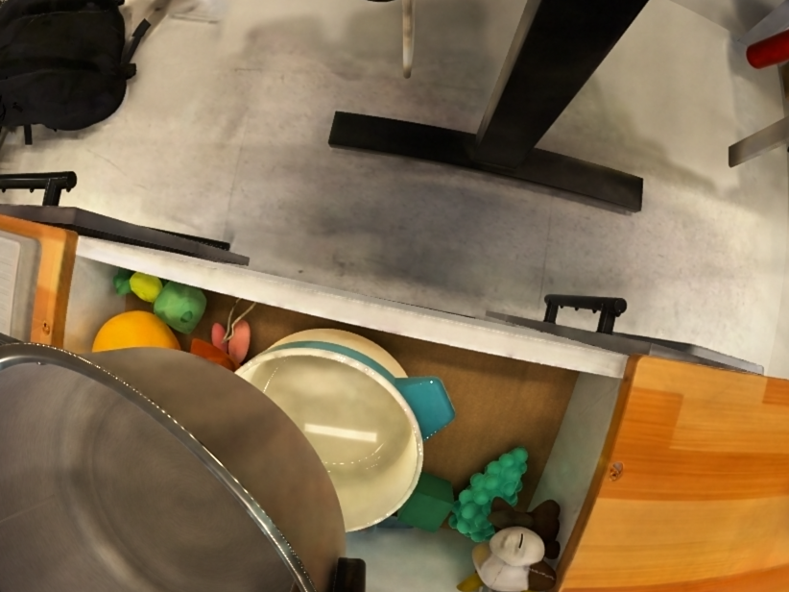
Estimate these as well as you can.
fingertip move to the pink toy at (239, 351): Left 7.4 centimetres, up 3.6 centimetres, forward 18.2 centimetres.
